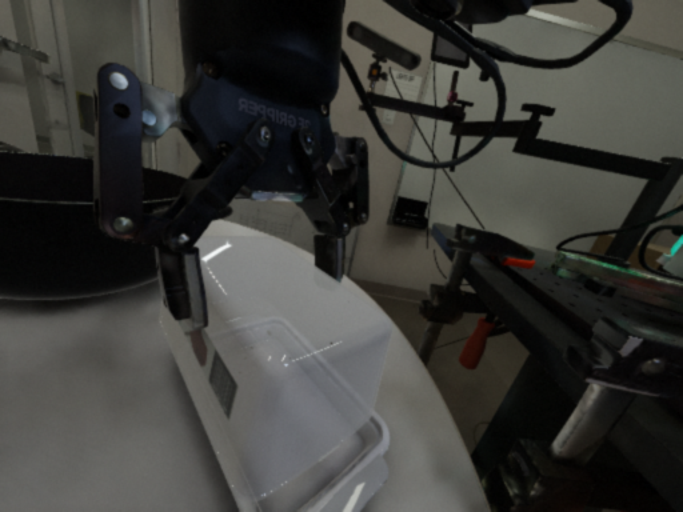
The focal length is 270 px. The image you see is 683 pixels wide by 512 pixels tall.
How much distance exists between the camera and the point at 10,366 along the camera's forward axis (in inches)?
7.66

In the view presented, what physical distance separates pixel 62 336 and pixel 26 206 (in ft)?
0.358

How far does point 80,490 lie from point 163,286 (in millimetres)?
129

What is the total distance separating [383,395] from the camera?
0.239 meters

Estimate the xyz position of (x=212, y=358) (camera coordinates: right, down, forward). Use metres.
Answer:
(-0.059, 0.046, 0.122)

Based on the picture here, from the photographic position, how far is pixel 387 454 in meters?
0.192

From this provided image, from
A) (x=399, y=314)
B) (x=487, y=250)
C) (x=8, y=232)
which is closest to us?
(x=8, y=232)

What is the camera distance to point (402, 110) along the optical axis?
0.627 meters

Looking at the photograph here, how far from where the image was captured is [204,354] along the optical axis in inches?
5.06

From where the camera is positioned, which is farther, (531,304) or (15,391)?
(531,304)

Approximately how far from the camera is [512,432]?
0.298 metres

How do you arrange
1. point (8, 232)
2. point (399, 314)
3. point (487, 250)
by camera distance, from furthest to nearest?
point (399, 314), point (487, 250), point (8, 232)

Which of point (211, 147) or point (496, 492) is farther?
point (496, 492)

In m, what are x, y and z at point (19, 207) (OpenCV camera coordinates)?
(-0.249, -0.038, 0.208)

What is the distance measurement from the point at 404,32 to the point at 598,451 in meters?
1.772

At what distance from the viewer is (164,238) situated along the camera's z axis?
10.6 cm

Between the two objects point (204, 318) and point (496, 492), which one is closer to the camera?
point (204, 318)

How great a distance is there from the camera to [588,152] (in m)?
0.462

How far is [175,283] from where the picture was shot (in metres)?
0.117

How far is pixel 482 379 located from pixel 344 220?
152.0cm

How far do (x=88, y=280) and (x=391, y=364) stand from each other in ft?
0.998

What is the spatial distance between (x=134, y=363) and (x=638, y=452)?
324 mm

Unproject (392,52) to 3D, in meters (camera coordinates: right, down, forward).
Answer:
(0.110, -0.434, 0.572)
